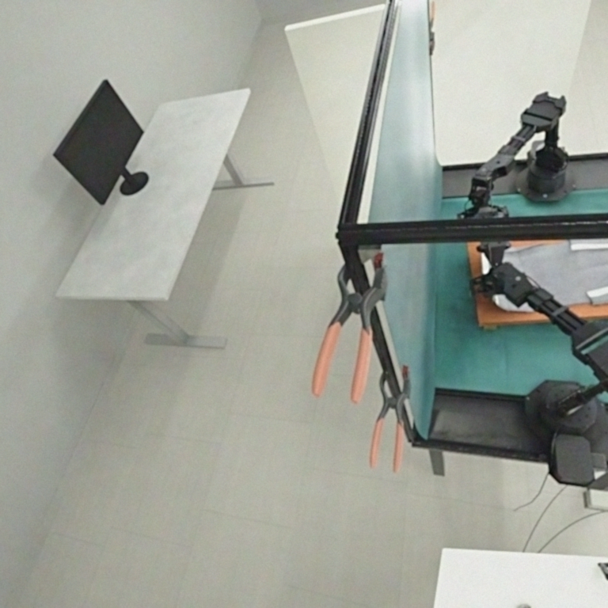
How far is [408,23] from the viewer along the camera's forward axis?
89.4cm

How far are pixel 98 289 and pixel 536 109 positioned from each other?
203.5 centimetres

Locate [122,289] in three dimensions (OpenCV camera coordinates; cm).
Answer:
(-90.6, -7.3, 212.2)

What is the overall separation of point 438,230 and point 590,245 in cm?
122.7

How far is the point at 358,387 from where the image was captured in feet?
1.487

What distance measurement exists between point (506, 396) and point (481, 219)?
102.6 cm

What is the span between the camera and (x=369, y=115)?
2.035ft

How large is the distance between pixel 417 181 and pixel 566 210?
848mm

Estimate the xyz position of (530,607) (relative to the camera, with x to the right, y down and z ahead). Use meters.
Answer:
(0.567, 0.759, 1.065)

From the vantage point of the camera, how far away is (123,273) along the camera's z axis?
2182mm

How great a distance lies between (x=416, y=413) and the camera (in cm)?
121.8

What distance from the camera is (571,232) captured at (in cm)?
43.8

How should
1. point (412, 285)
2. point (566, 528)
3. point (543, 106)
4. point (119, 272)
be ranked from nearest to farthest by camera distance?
point (412, 285)
point (543, 106)
point (566, 528)
point (119, 272)

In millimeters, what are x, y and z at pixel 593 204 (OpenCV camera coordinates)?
(1082, -372, 1593)

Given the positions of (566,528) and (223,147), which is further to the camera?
(223,147)

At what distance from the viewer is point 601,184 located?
5.342 feet

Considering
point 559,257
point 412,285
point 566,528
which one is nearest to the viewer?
point 412,285

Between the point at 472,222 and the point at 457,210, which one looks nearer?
the point at 472,222

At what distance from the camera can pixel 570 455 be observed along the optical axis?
1.140 meters

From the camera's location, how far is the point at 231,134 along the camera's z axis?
2.568 meters

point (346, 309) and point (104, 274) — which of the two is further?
point (104, 274)

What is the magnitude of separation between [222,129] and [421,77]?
1685 mm

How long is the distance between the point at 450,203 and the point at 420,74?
27.10 inches
